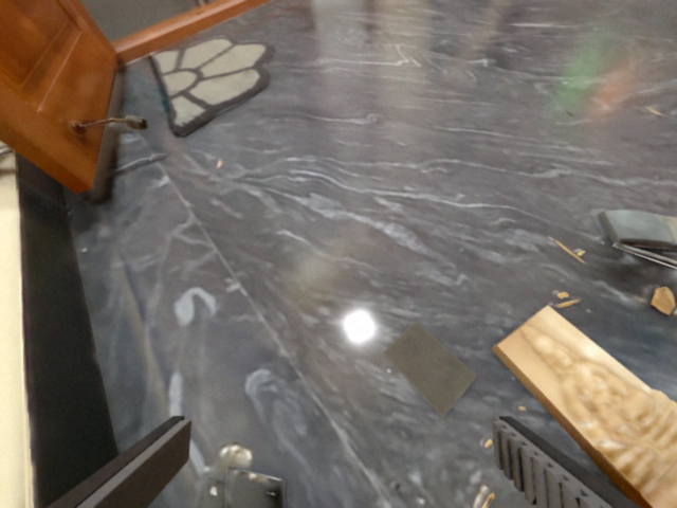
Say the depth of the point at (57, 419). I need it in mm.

Somewhere near 318mm.

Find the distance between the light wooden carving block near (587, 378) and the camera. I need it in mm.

Roughly 297mm from the viewpoint.

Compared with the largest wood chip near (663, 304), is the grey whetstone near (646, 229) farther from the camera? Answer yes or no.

Yes.

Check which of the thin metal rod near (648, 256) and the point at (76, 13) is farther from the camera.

It would be the point at (76, 13).

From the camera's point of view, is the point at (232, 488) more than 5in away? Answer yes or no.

Yes.

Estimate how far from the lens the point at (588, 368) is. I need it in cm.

30.3cm.

